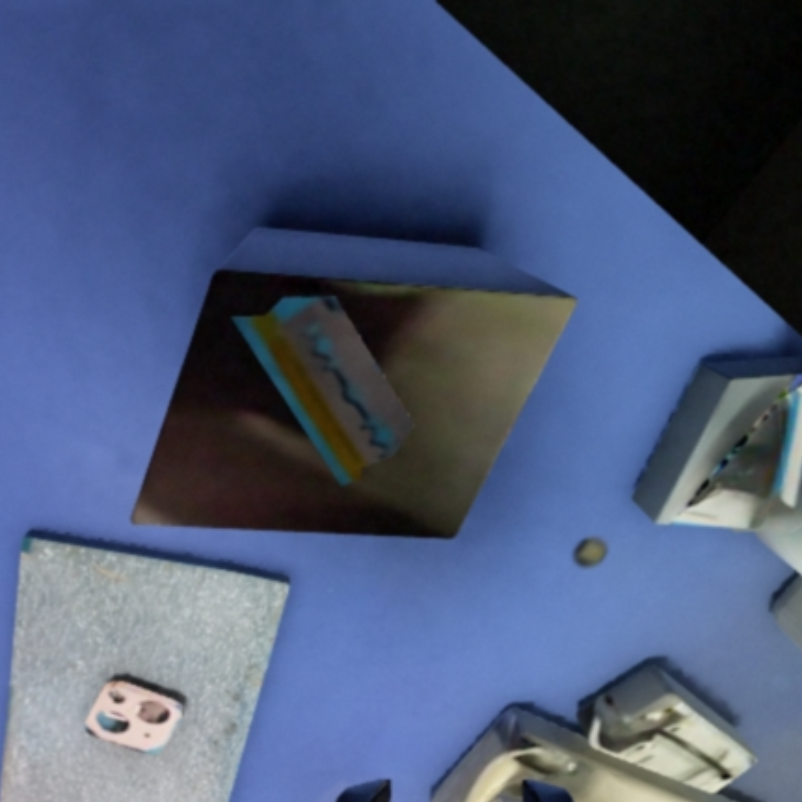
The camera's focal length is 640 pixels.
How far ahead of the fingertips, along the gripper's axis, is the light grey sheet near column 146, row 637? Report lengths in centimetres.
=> 10.4 cm.
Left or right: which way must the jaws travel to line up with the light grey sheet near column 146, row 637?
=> Left.
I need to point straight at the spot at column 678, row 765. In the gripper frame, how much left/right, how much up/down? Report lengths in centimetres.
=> 11.9 cm right, 8.9 cm down.
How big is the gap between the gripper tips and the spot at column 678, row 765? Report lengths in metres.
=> 0.230 m.
